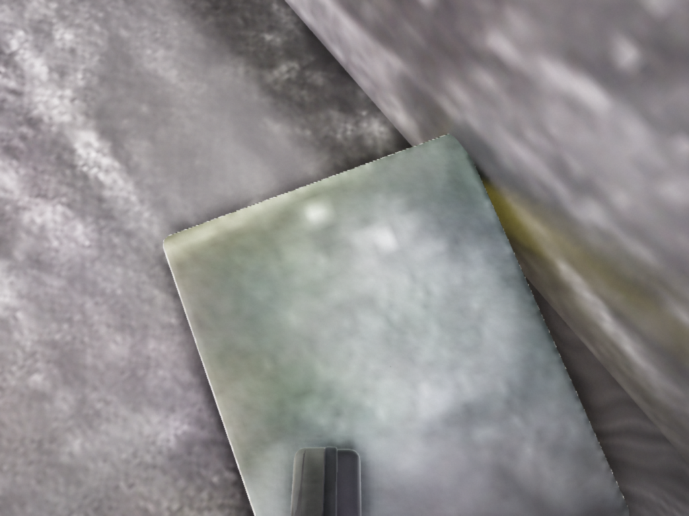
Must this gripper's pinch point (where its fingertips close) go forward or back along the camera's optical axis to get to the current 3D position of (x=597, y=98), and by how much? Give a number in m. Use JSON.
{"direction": "back", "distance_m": 0.028}

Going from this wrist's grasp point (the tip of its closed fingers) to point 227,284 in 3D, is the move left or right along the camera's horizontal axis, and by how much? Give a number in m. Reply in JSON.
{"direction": "left", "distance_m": 0.021}

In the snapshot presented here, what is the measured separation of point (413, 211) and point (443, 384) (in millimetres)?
36

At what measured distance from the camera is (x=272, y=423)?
0.12 metres

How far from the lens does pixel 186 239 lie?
0.415 ft

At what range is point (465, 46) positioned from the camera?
108 mm

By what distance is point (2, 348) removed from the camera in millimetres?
133

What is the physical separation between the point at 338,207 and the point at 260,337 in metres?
0.03

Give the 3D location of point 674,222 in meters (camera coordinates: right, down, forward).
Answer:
(0.051, -0.006, 0.094)

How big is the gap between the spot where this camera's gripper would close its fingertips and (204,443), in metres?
0.03

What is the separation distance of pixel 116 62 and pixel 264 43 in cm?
3.7

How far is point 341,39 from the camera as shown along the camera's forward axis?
14.6cm

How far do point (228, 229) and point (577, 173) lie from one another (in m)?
0.07

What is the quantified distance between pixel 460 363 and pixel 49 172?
0.338ft

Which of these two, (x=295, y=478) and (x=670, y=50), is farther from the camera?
(x=295, y=478)

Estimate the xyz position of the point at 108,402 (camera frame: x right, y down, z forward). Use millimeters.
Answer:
(-51, 31, 132)

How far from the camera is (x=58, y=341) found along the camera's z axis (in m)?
0.13

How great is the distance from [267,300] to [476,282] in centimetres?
4.3

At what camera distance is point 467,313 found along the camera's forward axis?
0.12 metres

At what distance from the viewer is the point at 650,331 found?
0.390ft

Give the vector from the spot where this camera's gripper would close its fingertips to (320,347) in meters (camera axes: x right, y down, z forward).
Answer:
(-0.002, -0.027, 0.004)

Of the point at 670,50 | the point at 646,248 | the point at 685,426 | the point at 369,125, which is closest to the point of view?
the point at 670,50

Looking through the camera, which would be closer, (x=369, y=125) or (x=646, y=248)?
(x=646, y=248)

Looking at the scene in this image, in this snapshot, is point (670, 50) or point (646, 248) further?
point (646, 248)

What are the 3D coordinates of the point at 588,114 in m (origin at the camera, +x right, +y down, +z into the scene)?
(0.038, -0.022, 0.094)

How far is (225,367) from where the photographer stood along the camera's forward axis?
0.12 m

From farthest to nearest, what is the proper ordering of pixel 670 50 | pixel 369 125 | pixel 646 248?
1. pixel 369 125
2. pixel 646 248
3. pixel 670 50
